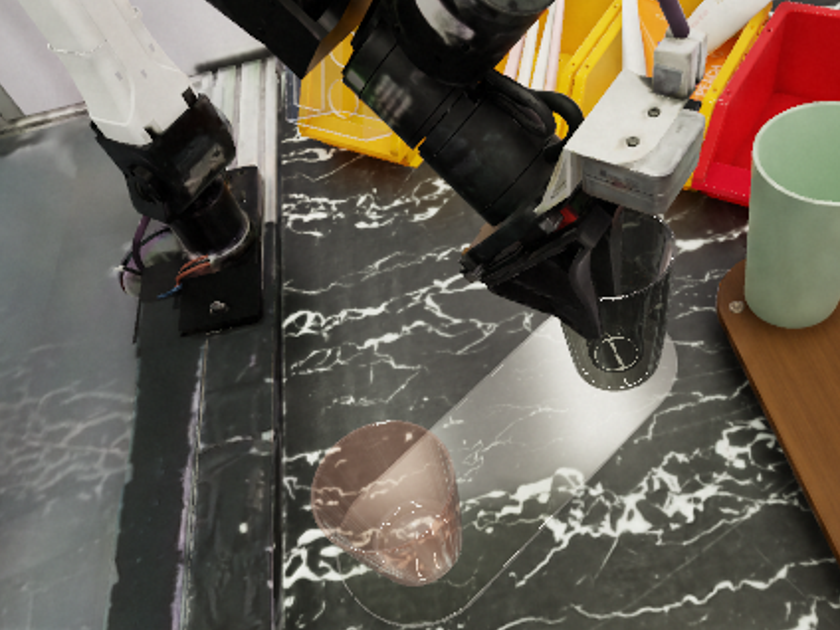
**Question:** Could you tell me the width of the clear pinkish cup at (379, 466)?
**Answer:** 10.1 cm

